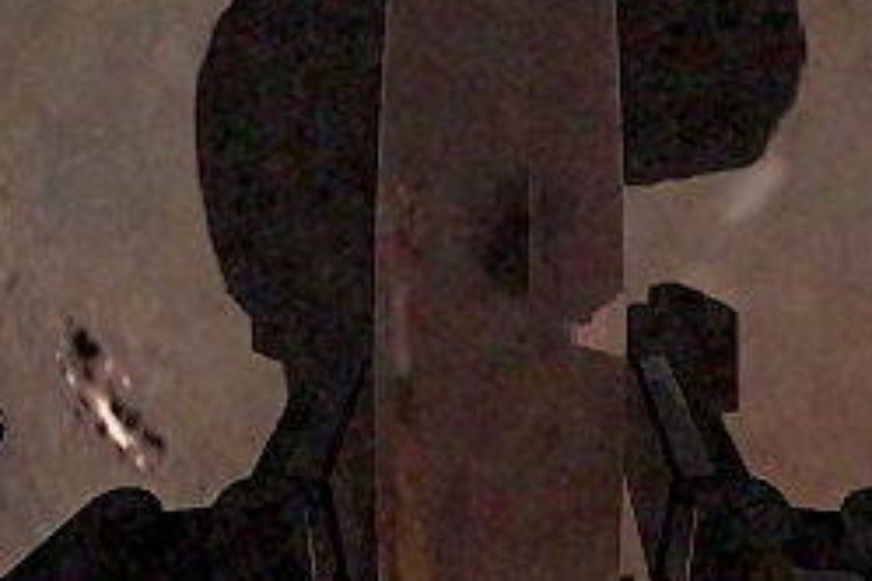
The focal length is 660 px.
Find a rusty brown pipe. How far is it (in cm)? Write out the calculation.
Position in the image: (541, 85)
Edges: (378, 129), (619, 119)
Apparent size = √((619 - 378)² + (129 - 119)²) = 241 px
Real size ≈ 3.9 cm
Depth = focal length · real size / apparent size = 660 · 3.9 / 241 = 10.7 cm
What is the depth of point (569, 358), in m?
0.094
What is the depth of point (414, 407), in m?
0.094
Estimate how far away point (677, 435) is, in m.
0.091
